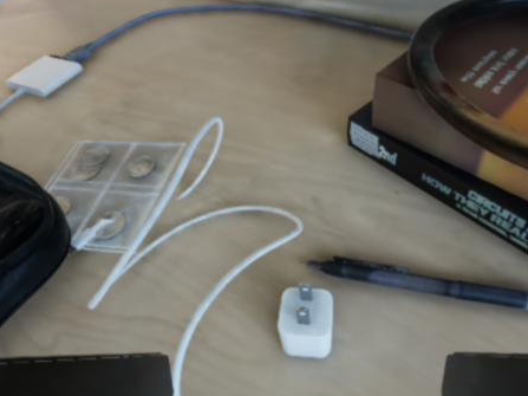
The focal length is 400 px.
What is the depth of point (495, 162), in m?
0.234
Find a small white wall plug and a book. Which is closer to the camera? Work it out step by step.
Small white wall plug: at (305, 318), depth ≈ 19.1 cm
Book: at (499, 215), depth ≈ 24.2 cm
Compare the depths: 19.1 < 24.2
Closer: small white wall plug
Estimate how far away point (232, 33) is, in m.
0.469
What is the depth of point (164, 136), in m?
0.348
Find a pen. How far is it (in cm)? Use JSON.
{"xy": [354, 266], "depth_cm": 23.6}
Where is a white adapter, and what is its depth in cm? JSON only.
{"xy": [41, 76], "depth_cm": 41.3}
